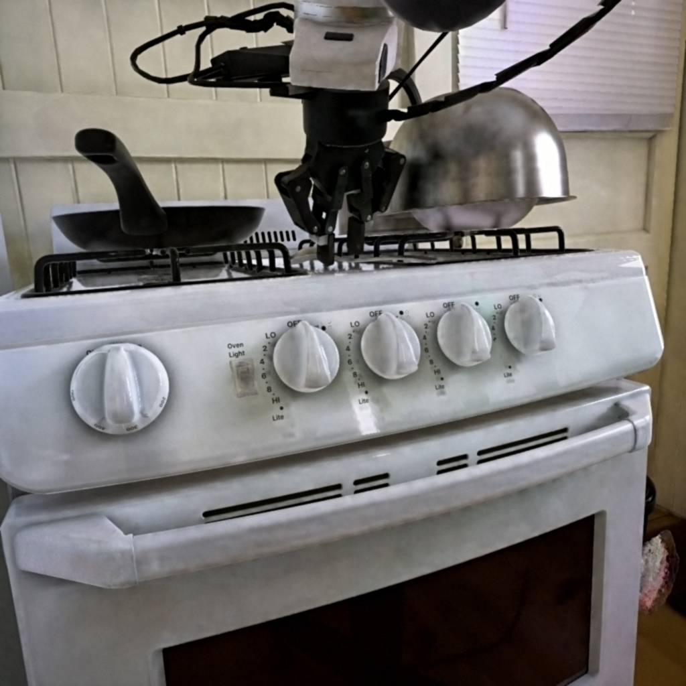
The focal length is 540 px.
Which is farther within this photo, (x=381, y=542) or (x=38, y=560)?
(x=381, y=542)

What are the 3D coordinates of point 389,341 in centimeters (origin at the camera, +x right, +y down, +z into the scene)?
(3.6, -0.1, 42.2)

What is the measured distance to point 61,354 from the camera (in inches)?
14.38

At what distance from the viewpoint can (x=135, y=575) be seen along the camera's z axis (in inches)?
13.47

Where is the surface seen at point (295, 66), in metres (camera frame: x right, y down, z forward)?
(-0.033, -0.192, 0.374)

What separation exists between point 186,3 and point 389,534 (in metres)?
0.938

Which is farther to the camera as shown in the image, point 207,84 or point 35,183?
point 35,183

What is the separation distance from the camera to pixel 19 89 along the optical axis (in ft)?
2.829

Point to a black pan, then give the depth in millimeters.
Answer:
[84, 228], 607 millimeters

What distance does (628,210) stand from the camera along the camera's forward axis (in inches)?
61.10

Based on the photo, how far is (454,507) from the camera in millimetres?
412

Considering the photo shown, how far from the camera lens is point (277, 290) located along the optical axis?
0.426 meters

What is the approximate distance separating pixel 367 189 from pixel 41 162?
662 mm

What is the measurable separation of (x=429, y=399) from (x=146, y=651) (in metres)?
0.289

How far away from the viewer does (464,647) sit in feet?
1.704

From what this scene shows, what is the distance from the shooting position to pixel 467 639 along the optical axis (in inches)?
20.44

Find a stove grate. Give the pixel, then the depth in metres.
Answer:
(59, 265), 0.597 metres

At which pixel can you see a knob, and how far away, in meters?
[122,404], 0.337 meters

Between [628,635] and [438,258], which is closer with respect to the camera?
[628,635]

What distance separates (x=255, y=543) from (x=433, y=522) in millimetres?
177
